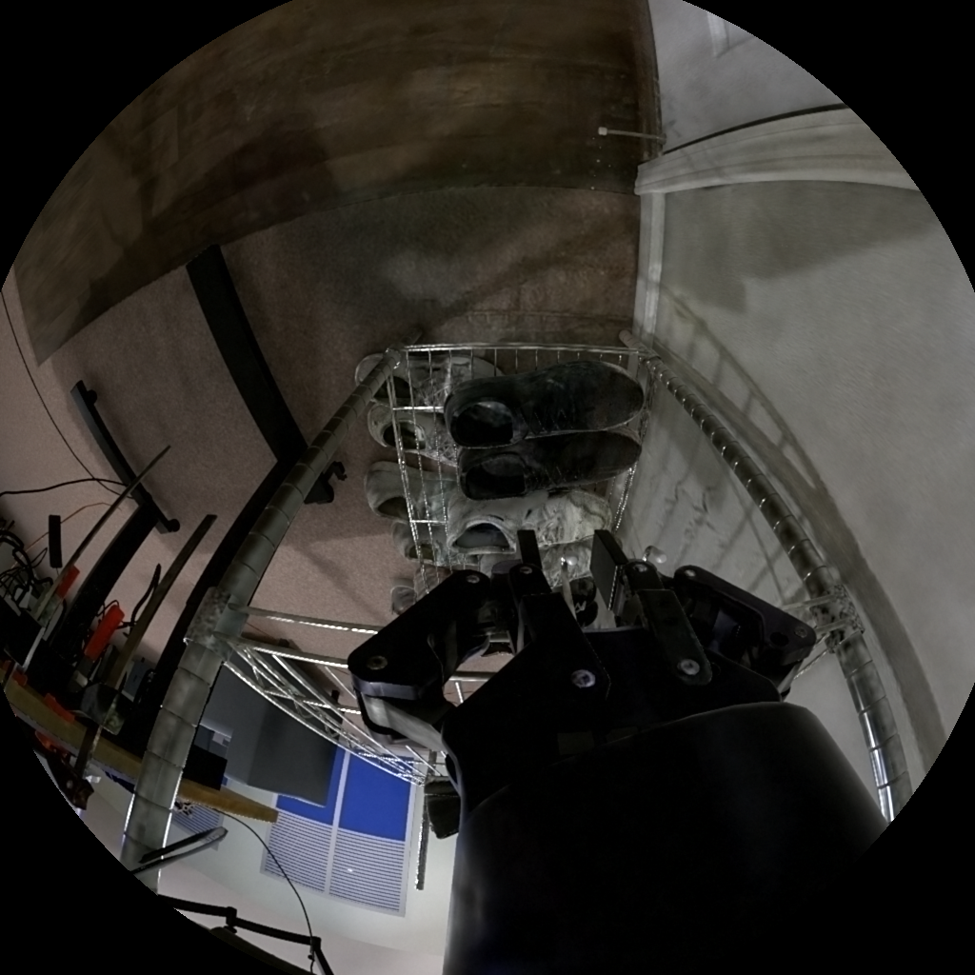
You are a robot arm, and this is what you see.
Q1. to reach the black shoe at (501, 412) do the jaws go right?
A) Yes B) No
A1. B

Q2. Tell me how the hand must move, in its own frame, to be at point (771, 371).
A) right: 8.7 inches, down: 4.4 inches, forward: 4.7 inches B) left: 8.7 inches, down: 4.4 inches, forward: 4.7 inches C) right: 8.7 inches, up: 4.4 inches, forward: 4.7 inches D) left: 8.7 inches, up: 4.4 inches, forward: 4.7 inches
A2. C

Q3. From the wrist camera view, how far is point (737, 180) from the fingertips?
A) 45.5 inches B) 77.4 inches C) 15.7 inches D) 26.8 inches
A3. C

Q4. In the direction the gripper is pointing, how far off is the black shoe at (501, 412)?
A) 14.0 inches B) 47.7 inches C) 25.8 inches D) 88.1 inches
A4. A

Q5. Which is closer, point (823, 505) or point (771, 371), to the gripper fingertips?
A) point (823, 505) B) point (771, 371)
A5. A

